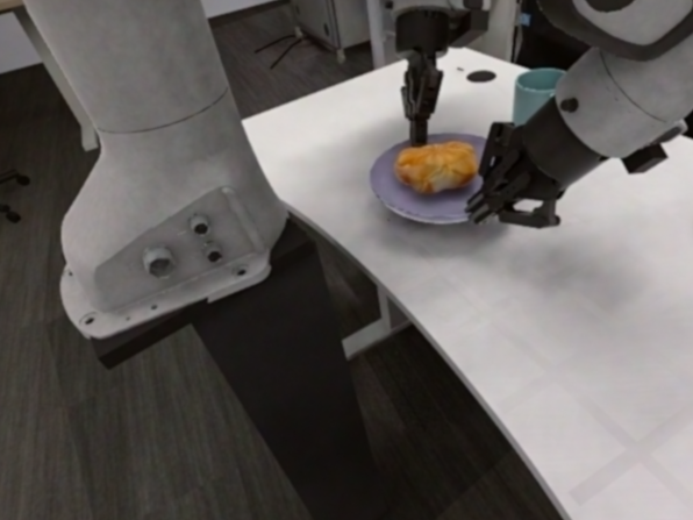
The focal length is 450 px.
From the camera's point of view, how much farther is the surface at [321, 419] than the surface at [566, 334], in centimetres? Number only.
18.4
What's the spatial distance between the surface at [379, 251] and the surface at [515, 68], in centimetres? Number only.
58.9
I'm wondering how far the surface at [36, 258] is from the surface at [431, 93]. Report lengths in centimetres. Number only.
192.3
